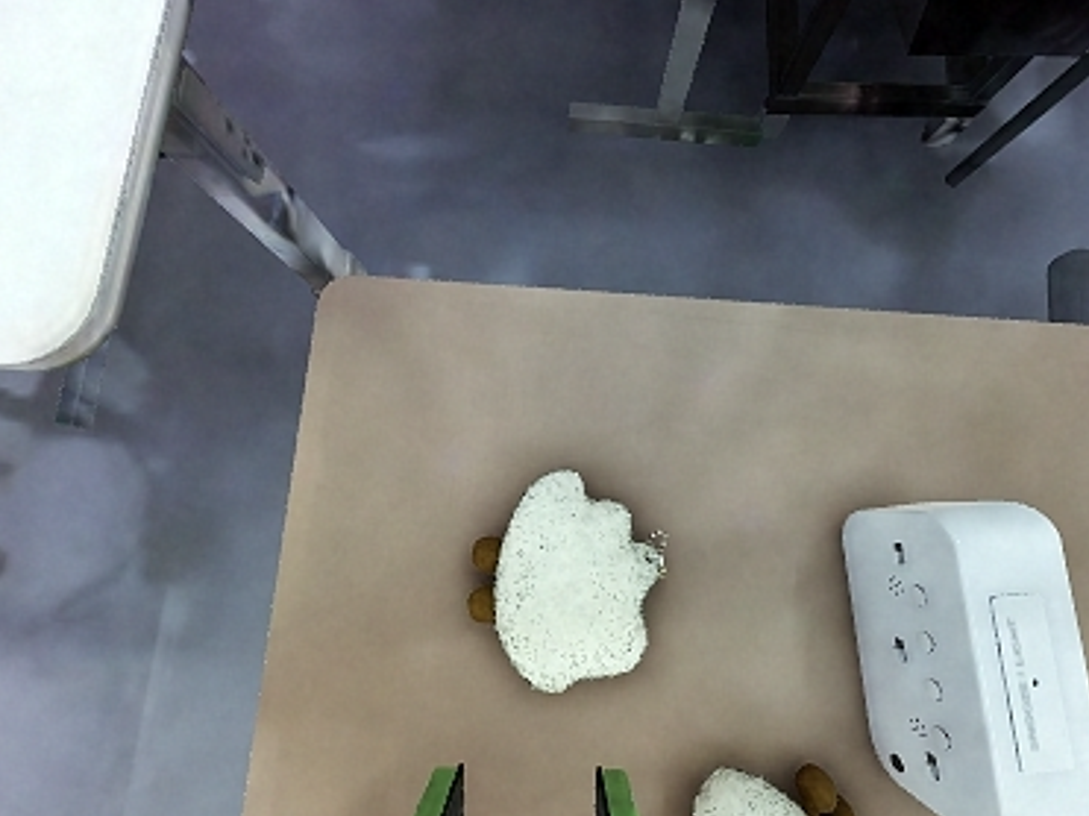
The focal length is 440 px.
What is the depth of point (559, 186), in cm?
122.7
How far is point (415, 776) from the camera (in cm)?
23.1
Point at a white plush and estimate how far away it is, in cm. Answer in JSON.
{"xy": [562, 623], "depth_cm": 20.6}
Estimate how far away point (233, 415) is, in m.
1.147
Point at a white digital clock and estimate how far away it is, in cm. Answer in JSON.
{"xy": [964, 632], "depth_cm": 17.5}
